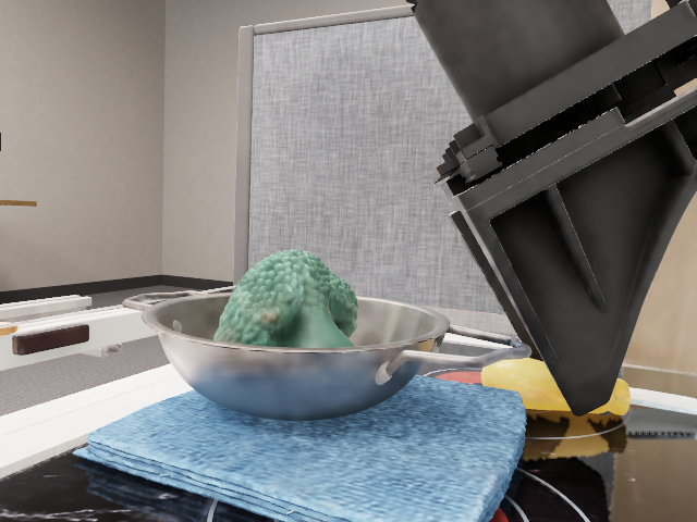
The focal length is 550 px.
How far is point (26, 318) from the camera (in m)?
0.396
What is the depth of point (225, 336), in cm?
16.3
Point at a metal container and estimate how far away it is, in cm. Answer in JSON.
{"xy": [405, 335], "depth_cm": 20.4}
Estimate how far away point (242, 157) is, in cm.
53.5
